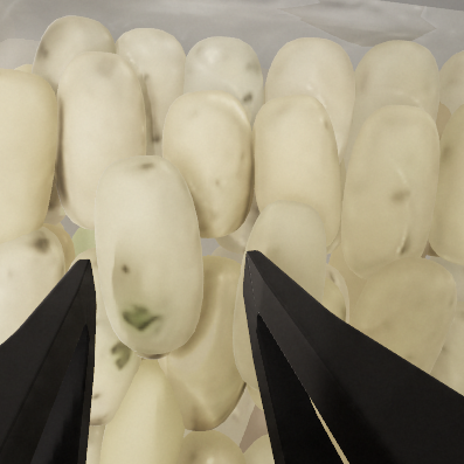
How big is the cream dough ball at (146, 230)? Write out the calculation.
Real size ≈ 5.6 cm
Edge pixels: (139, 155), (159, 353)
Size in the image = √((159 − 139)² + (353 − 155)²) = 199 px
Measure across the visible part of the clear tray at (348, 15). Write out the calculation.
Real size ≈ 5.5 cm
Edge pixels: (287, 12), (432, 31)
Size in the image = √((432 − 287)² + (31 − 12)²) = 146 px
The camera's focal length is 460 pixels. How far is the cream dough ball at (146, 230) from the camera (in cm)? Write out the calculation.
Depth = focal length × real size / size in the image = 460 × 5.6 / 199 = 12.9 cm
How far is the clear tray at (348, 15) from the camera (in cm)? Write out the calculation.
Depth = focal length × real size / size in the image = 460 × 5.5 / 146 = 17.3 cm
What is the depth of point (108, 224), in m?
0.125
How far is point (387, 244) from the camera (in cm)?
15.1
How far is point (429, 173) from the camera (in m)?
0.150
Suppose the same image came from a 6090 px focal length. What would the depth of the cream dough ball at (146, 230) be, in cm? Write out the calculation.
Depth = focal length × real size / size in the image = 6090 × 5.6 / 199 = 171.4 cm
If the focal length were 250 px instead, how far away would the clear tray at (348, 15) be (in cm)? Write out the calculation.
Depth = focal length × real size / size in the image = 250 × 5.5 / 146 = 9.4 cm
